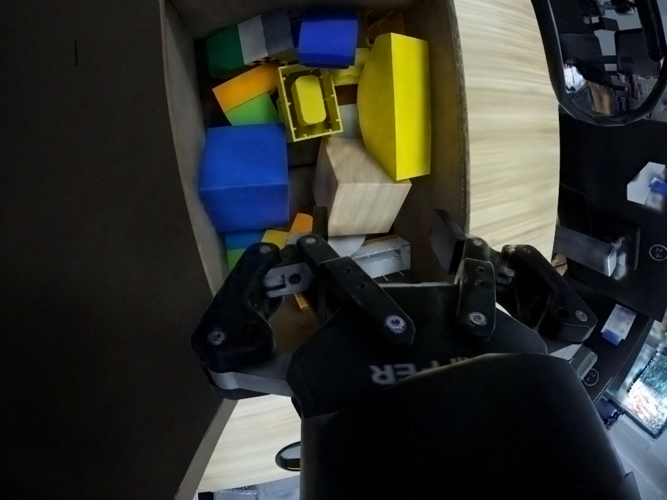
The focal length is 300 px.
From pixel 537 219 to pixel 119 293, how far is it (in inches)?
17.58

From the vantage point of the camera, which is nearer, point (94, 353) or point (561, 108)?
point (94, 353)

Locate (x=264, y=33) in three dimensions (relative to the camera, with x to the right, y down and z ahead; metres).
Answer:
(-0.044, -0.138, 0.152)

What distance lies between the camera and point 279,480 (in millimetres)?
589

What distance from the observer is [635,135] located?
10.50 inches

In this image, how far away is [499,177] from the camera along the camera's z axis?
30.1 centimetres

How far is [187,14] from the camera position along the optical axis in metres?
0.119

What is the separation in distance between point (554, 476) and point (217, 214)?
190mm

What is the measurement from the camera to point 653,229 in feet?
1.032

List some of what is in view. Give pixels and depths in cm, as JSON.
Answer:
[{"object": "yellow brick", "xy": [318, 117], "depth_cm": 16.8}, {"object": "blue curved brick", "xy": [317, 38], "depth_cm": 13.5}]

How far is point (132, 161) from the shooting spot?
0.295 feet

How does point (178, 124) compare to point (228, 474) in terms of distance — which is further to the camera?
point (228, 474)

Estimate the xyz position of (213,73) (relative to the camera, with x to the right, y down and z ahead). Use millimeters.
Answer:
(-85, -125, 175)

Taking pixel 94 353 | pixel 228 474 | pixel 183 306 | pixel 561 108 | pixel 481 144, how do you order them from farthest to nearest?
1. pixel 561 108
2. pixel 228 474
3. pixel 481 144
4. pixel 183 306
5. pixel 94 353

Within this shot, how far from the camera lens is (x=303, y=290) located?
0.416ft

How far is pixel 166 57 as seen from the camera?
100 mm

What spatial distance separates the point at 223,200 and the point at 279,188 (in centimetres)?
3.4

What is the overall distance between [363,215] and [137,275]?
148 millimetres
